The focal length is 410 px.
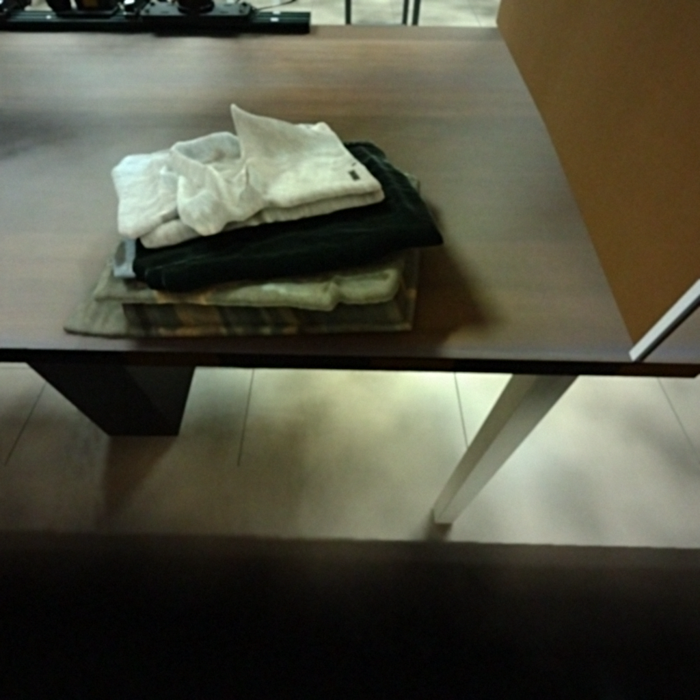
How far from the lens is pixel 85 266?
42.1 centimetres

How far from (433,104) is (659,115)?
354 millimetres

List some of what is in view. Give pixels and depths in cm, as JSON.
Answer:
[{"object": "white folded clothes", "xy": [277, 168], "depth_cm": 39.6}]

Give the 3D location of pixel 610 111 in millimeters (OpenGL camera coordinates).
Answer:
(266, 243, -423)

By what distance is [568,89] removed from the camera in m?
0.523

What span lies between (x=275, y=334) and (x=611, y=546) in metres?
1.011

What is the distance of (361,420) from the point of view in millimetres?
1145

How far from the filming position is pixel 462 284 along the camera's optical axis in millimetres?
409

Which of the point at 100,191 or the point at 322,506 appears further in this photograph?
the point at 322,506

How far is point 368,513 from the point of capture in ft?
3.289

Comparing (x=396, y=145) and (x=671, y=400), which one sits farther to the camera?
(x=671, y=400)

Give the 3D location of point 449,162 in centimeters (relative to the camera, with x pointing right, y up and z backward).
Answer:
(12.9, 24.3, -53.6)

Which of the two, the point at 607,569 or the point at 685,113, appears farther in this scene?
the point at 607,569

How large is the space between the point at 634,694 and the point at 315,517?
2.355ft

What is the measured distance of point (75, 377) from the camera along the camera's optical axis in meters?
0.868

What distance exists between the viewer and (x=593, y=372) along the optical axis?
37.3 cm

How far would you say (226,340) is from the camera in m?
0.368

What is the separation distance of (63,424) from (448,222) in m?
1.170
